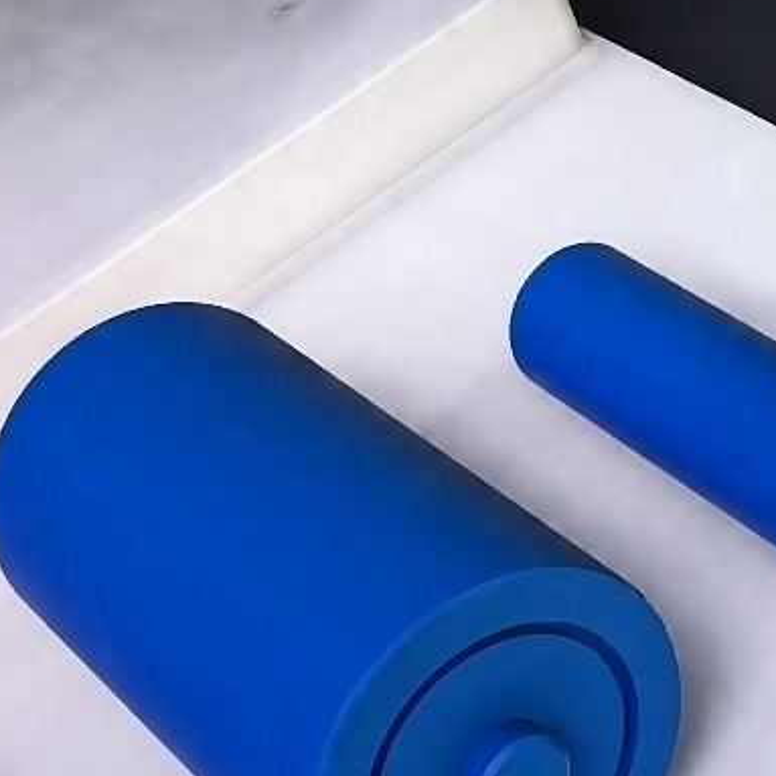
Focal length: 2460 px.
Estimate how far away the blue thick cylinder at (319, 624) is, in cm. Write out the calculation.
Physical span ≈ 3.1 cm
Endpoints: (181, 763), (472, 472)
Span in the image = sqrt((472 - 181)^2 + (763 - 472)^2) = 412 px
Distance from the camera = focal length * physical span / span in the image = 2460 * 3.1 / 412 = 18.5 cm
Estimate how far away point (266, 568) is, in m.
0.180
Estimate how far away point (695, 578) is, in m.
0.211
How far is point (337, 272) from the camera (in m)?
0.264
